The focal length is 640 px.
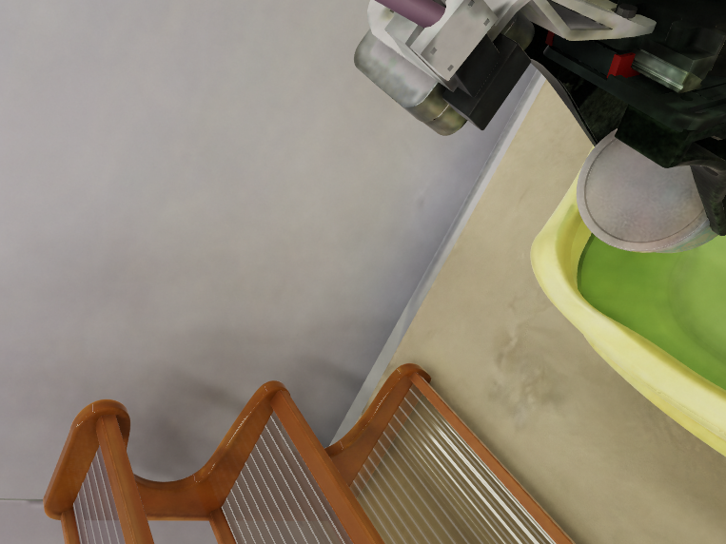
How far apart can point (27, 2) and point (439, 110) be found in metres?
0.348

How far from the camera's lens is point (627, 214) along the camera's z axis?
31.3 centimetres

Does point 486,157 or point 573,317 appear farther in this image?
point 486,157

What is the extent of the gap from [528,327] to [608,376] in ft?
0.259

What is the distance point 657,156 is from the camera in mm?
202

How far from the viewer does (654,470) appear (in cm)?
47.1

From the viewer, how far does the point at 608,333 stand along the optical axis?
353 mm

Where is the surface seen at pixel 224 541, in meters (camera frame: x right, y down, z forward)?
(-0.120, 0.231, 0.541)

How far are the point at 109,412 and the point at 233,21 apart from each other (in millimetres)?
313

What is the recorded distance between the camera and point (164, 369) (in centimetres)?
59.6

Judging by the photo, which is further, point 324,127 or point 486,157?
point 486,157

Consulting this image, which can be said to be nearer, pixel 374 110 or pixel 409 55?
pixel 409 55

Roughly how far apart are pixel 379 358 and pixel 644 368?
406 millimetres

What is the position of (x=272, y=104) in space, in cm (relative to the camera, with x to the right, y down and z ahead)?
(-7.7, -14.2, 53.8)

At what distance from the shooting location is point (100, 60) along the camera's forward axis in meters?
0.448

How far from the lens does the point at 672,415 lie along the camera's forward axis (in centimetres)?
38.3

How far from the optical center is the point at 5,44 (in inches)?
16.15
